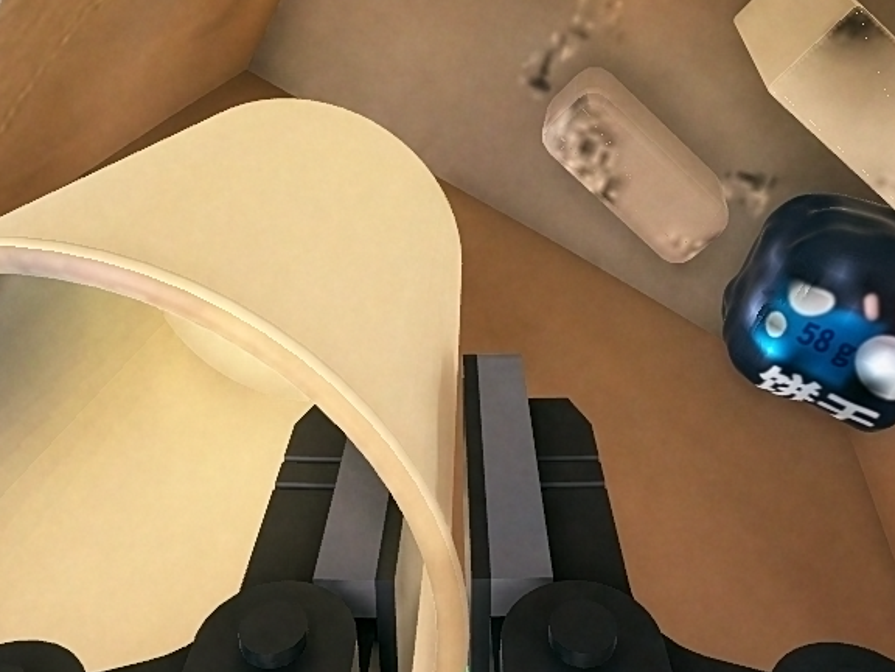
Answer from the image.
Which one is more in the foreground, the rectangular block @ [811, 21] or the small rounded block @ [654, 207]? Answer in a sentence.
Between the rectangular block @ [811, 21] and the small rounded block @ [654, 207], the one more in the foreground is the rectangular block.
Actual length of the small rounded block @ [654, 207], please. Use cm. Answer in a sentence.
The actual length of the small rounded block @ [654, 207] is close to 6.0 centimeters.
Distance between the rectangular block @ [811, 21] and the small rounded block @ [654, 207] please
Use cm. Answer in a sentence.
The direct distance between the rectangular block @ [811, 21] and the small rounded block @ [654, 207] works out to 7.0 centimeters.
